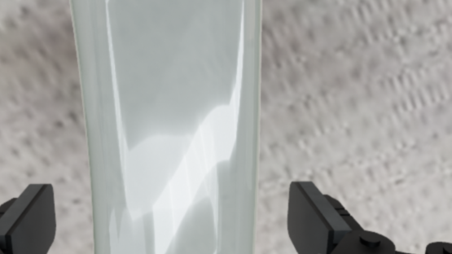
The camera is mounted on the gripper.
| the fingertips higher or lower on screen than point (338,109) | Lower |
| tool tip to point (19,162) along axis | 3.1 centimetres |
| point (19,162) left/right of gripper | Left |
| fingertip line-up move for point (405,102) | 10.4 centimetres right; 3.0 centimetres up |
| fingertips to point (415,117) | 11.0 centimetres right; 2.3 centimetres up; 3.2 centimetres forward |
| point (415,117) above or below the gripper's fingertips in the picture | Above |
